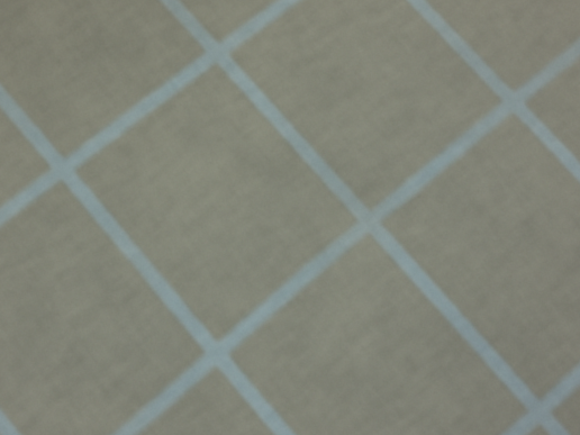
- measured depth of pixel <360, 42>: 0.266 metres.
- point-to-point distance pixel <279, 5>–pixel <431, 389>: 0.085 metres.
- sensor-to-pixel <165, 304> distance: 0.244 metres.
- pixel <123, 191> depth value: 0.250 metres.
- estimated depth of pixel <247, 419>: 0.239 metres.
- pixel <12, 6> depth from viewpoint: 0.259 metres.
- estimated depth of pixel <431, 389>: 0.245 metres.
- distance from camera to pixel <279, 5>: 0.267 metres.
